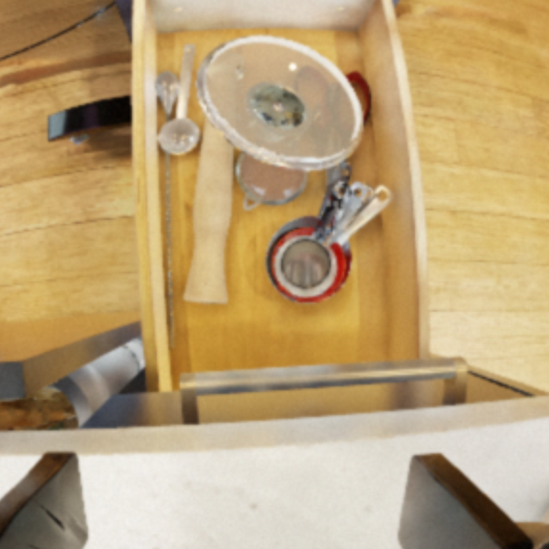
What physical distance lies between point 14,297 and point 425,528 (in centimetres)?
116.8

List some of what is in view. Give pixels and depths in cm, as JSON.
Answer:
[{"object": "glass pot lid", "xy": [312, 100], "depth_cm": 45.3}]

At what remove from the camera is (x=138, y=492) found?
0.153 m

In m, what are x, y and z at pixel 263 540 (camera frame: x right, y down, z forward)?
(-0.003, 0.109, 0.158)

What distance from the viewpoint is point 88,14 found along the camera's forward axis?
105.5cm

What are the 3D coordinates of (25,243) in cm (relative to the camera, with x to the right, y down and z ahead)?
(-63.3, -10.6, 101.3)

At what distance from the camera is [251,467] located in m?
0.159

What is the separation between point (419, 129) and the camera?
3.765ft

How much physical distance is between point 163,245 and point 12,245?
0.783 meters

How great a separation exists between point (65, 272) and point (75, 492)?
1.070m

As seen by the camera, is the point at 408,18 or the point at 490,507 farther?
the point at 408,18

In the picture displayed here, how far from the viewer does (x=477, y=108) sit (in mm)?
1175

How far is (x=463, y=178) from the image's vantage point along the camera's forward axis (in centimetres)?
115.8

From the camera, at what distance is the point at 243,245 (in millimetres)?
471

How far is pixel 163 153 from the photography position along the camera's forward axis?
0.466 meters

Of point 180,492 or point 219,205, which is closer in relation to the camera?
point 180,492

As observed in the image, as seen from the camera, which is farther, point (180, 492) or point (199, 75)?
point (199, 75)

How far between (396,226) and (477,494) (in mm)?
405
